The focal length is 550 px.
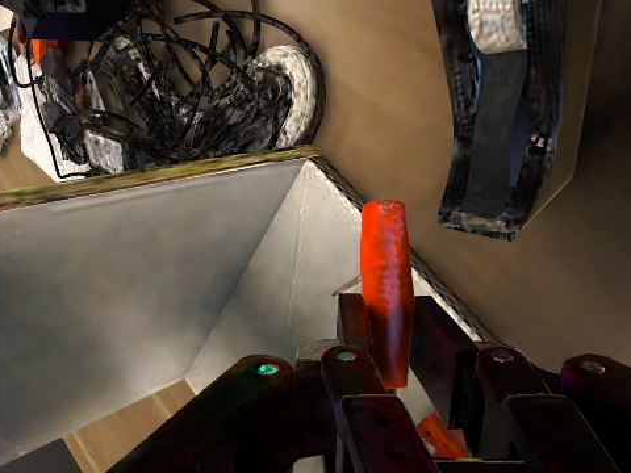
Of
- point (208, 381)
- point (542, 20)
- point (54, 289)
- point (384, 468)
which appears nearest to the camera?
point (384, 468)

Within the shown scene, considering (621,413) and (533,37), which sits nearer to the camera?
(621,413)

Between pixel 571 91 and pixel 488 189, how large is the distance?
0.183 feet

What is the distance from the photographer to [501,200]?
253 millimetres

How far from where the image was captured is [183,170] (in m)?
0.31

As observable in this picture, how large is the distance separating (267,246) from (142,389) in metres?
0.20

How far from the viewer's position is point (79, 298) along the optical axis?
32.6 centimetres

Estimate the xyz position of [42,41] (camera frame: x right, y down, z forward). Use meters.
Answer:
(-0.297, -0.212, 0.582)

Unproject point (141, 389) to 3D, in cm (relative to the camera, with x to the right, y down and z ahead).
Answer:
(-16.1, 14.2, 50.1)

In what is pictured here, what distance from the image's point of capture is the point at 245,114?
1.385 ft

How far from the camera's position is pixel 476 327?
0.33m

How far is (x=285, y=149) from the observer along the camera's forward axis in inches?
14.89

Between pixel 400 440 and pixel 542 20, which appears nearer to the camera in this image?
pixel 400 440

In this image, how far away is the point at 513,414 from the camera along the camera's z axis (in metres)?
0.10

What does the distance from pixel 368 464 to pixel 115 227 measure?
9.71 inches

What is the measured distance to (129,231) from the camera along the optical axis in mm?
310

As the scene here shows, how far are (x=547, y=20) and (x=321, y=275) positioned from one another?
223 mm
